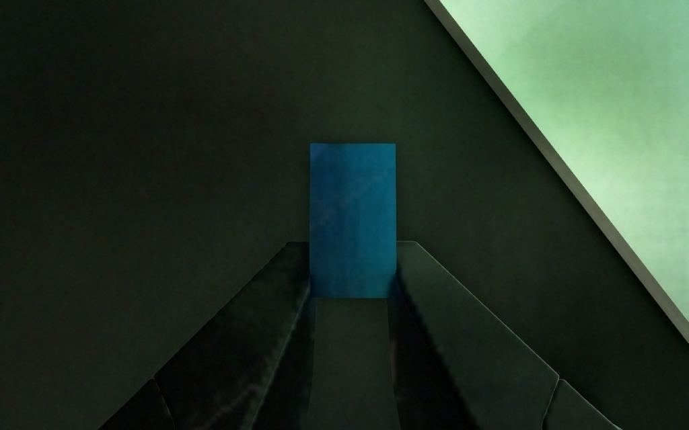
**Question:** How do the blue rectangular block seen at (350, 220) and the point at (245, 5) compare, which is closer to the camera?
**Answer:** The blue rectangular block seen at (350, 220) is nearer the lens.

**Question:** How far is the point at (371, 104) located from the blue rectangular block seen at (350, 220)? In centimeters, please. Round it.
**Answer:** About 5 cm apart.

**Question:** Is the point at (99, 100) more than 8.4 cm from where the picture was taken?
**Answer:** Yep

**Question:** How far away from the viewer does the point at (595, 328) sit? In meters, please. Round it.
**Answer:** The camera is 0.11 m from the point at (595, 328).

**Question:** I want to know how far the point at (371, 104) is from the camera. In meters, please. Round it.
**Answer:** I'd say 0.11 m.

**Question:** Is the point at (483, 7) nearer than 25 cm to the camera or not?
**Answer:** Yep

